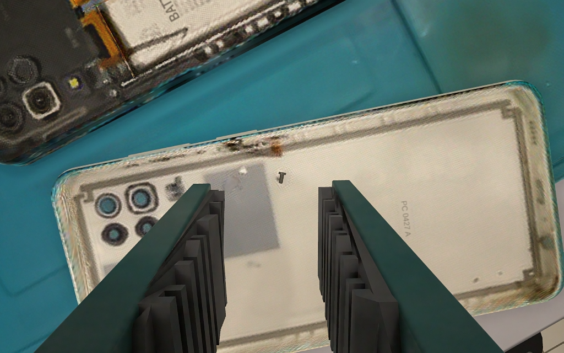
Do you need to move left to be aligned with the surface at (15,337)? Write 1 for yes and 0 for no.

1

The surface at (95,253) relative to the end effector axis, up/down, as seen from the wrist camera?

2.6 centimeters down

Does the end effector have to travel left to line up with the surface at (95,253)? Write 1 for yes and 0 for no.

1

I need to line up with the surface at (252,103). How far sideways?

0.7 centimeters left

Distance from the jaw tips to the surface at (15,337) along the approach axis?

About 3.3 centimeters

How far ahead of the fingertips, in the direction they point, is the surface at (252,103)?

About 5.1 centimeters

Given the gripper's current pointing direction, how far ahead of the fingertips is the surface at (95,253)?

About 3.7 centimeters

